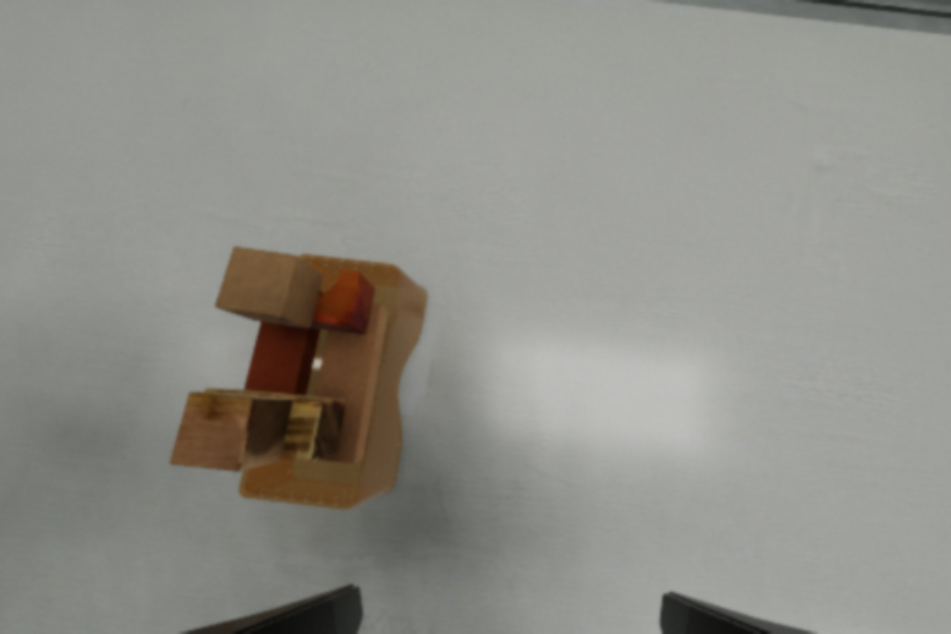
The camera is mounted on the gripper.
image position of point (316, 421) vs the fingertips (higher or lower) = Higher
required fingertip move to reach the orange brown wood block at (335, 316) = Left 90 mm, up 51 mm and forward 104 mm
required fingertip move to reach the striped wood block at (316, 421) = Left 94 mm, up 5 mm and forward 80 mm
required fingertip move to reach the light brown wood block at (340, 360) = Left 98 mm, up 21 mm and forward 121 mm
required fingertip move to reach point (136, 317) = Left 301 mm, up 23 mm and forward 211 mm
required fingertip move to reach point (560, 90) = Right 46 mm, up 217 mm and forward 318 mm
